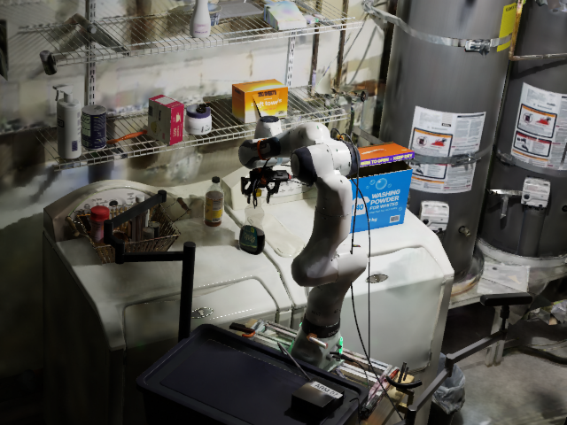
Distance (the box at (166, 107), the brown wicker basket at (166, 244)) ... 0.5 m
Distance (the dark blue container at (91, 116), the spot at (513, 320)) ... 2.2 m
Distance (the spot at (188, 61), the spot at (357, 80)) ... 0.8 m
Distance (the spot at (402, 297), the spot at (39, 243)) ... 1.4 m
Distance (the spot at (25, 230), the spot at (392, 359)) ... 1.5 m
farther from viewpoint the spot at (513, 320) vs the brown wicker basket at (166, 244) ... The spot at (513, 320)
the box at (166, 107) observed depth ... 4.1 m
